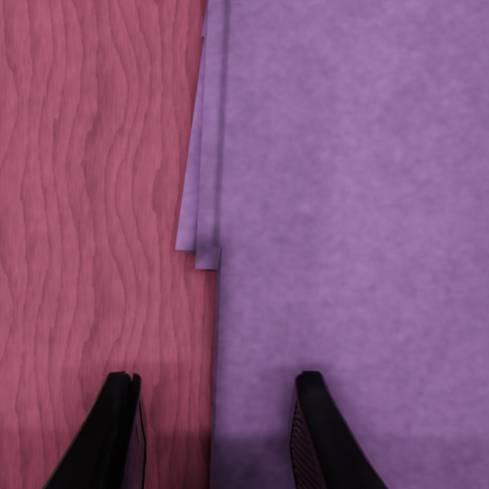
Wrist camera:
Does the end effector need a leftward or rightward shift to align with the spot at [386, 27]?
right
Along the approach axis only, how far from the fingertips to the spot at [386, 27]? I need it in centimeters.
7.0 centimetres
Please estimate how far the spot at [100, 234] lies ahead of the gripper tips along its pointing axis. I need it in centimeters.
4.8 centimetres
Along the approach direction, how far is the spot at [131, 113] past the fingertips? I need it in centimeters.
7.1 centimetres
